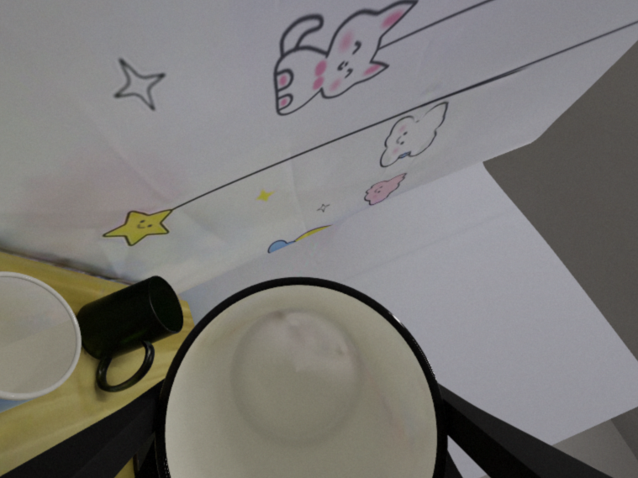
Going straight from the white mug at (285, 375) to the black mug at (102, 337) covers 26.5 centimetres.
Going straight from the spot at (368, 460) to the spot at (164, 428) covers 8.2 centimetres.
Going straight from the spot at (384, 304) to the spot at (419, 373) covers 62.5 centimetres.
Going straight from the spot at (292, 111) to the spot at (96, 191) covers 21.9 centimetres.
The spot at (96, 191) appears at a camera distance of 24.7 centimetres.
